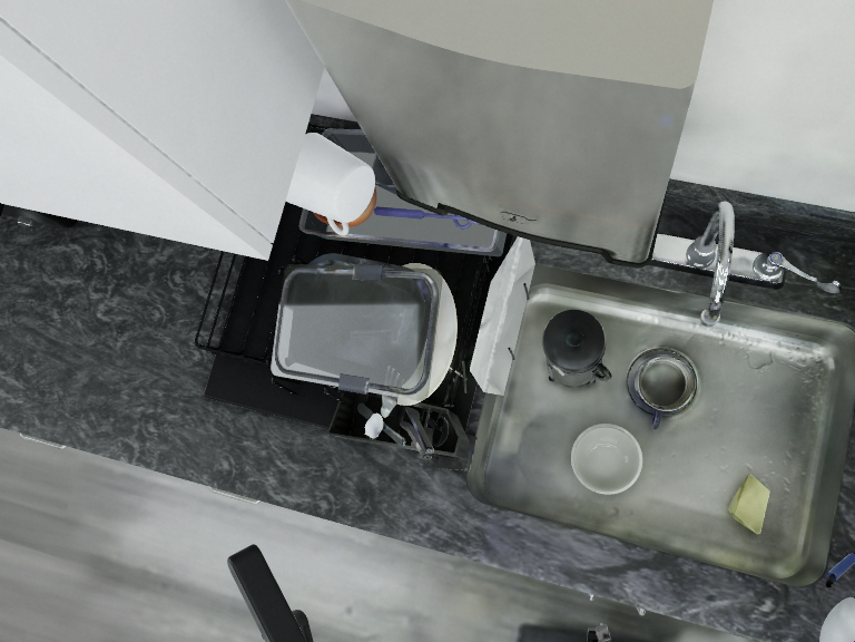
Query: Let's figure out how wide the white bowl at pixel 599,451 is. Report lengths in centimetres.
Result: Roughly 11 centimetres
